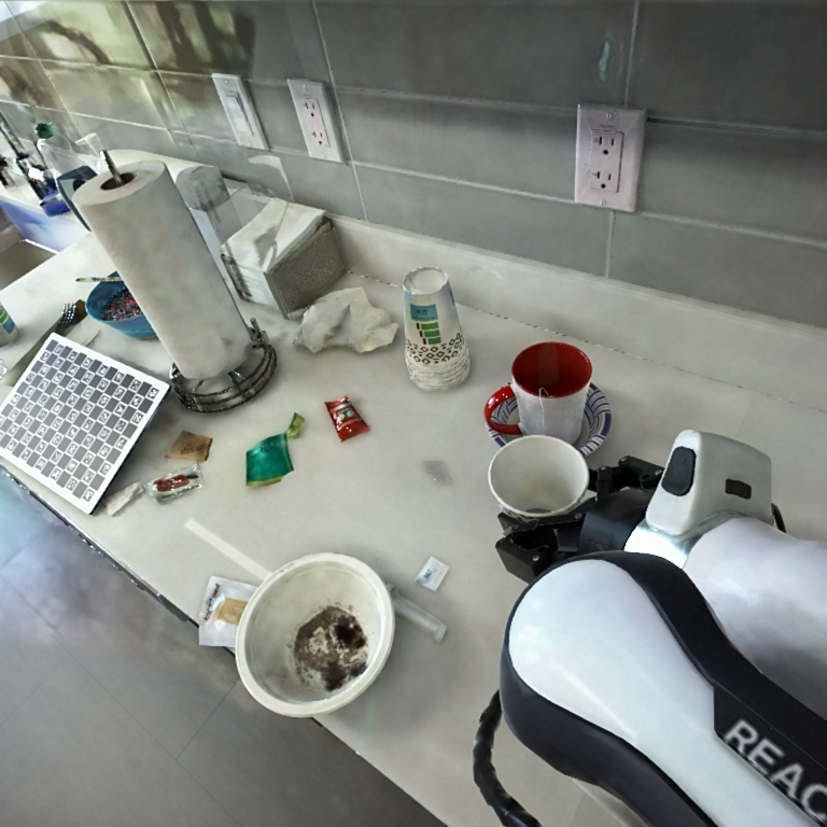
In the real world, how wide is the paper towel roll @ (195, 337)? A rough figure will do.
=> 12cm
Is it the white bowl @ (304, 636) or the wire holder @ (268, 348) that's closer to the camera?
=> the white bowl
